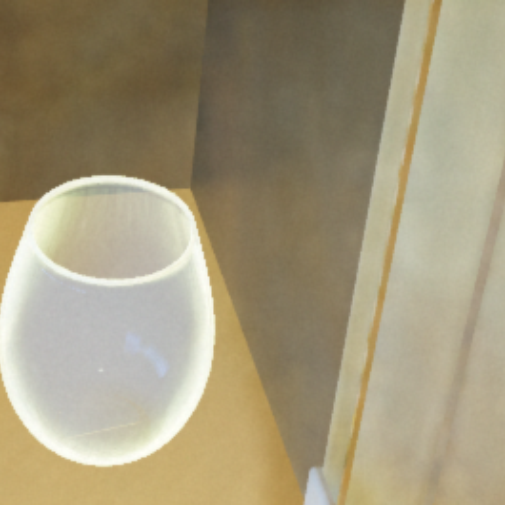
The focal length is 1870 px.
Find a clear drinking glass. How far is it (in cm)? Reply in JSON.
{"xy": [94, 357], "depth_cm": 72.3}
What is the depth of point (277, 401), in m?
0.804
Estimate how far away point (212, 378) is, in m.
0.829
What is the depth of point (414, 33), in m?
0.532
